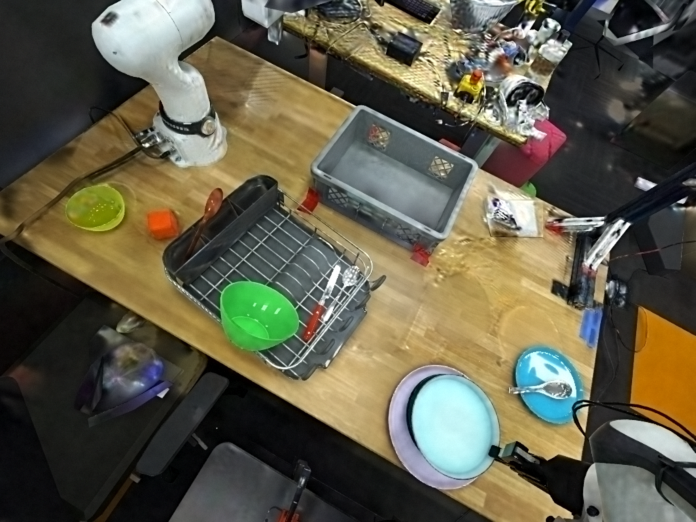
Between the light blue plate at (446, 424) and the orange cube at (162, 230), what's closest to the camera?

the light blue plate

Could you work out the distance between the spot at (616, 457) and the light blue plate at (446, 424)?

about 327 millimetres

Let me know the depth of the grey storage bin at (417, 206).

about 965 millimetres

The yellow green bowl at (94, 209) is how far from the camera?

about 807 millimetres

